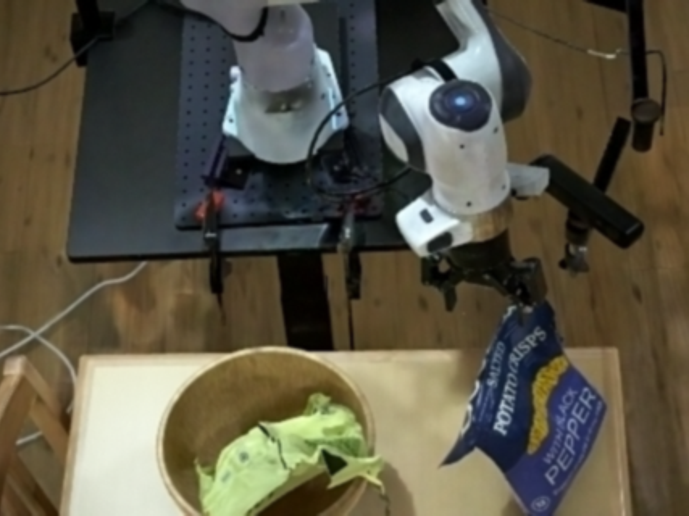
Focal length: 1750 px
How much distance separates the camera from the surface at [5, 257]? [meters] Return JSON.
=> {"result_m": 3.54}
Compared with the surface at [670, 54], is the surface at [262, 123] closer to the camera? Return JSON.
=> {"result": true}
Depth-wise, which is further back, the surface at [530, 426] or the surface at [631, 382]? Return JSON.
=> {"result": "surface at [631, 382]"}
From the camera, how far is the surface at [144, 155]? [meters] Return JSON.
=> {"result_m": 2.64}
